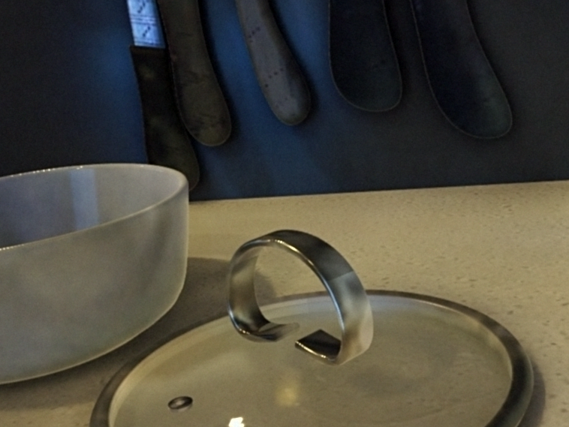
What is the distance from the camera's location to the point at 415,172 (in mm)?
595

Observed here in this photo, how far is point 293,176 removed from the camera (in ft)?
2.04

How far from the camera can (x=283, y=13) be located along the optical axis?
1.916ft

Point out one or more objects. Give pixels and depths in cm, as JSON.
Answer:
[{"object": "knife", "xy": [366, 63], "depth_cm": 56.1}, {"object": "pot lid", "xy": [324, 409], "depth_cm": 26.5}]

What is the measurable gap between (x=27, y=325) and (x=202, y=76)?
305mm

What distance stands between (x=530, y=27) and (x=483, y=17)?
3.4 centimetres

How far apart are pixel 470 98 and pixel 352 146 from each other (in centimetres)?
10.0

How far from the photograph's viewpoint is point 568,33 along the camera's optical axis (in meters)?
0.54

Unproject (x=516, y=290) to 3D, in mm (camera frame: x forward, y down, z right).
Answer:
(385, 39, 117)

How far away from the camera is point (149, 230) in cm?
36.2

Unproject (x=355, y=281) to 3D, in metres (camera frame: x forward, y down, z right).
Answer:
(0.285, 0.025, 0.026)

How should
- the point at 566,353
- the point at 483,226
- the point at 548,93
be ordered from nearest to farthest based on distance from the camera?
the point at 566,353, the point at 483,226, the point at 548,93

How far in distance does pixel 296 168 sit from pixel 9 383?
30.9cm

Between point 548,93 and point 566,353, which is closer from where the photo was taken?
point 566,353

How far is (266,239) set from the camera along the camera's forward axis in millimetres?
298

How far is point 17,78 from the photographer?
0.66 meters

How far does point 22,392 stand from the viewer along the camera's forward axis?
0.35 metres
